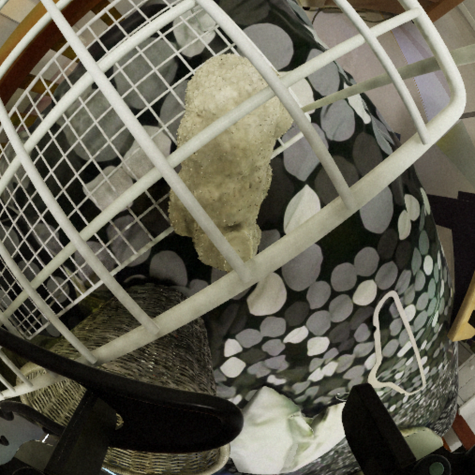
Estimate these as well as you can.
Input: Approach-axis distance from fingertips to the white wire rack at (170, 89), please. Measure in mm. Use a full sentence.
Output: To be level with the white wire rack at (170, 89), the gripper must still advance 170 mm.
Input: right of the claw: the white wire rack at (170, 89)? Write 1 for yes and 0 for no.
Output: 0
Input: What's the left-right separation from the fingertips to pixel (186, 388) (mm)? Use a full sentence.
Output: For the fingers to line up with pixel (186, 388), the hand should shift 37 mm left.
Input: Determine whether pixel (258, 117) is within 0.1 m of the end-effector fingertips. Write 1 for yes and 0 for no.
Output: 0
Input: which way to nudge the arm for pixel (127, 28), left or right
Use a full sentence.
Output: To line up with pixel (127, 28), the gripper must shift left.
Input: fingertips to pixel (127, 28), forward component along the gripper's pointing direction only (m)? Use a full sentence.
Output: Along the gripper's pointing direction, pixel (127, 28) lies ahead of the fingertips by 0.290 m.
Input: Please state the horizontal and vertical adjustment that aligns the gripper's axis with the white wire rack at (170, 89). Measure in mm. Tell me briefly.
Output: It's 52 mm left and 154 mm up.
